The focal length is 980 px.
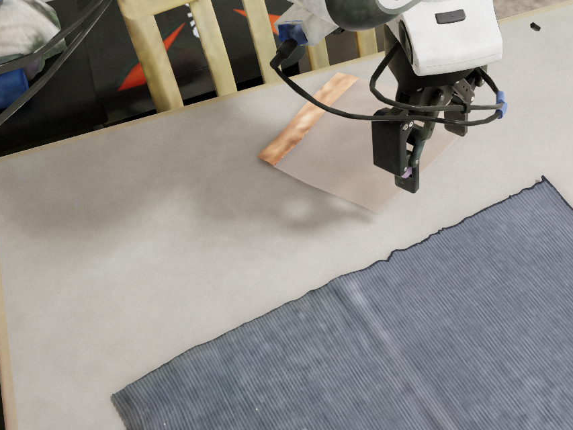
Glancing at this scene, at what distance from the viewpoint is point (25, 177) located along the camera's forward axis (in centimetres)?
100.1

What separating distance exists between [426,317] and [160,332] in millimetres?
232

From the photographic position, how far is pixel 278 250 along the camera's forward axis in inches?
35.60

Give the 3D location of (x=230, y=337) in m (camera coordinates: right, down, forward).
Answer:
(-0.049, 0.106, 0.845)

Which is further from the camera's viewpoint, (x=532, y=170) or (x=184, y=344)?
(x=532, y=170)

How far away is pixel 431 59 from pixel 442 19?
0.03m

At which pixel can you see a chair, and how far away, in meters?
(214, 44), 1.117 meters

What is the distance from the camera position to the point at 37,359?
85.6cm

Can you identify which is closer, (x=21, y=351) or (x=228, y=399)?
(x=228, y=399)

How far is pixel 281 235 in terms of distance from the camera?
3.003 ft

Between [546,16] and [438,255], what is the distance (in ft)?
1.16

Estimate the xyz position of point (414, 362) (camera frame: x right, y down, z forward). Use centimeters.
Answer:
(10.6, 12.2, 80.9)

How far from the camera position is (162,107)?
1126 mm

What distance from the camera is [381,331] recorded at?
0.83 metres

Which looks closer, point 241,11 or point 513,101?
point 513,101

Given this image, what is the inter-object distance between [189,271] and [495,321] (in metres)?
0.28

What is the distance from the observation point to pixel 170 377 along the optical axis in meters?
0.83

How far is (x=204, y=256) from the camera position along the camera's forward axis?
90.9cm
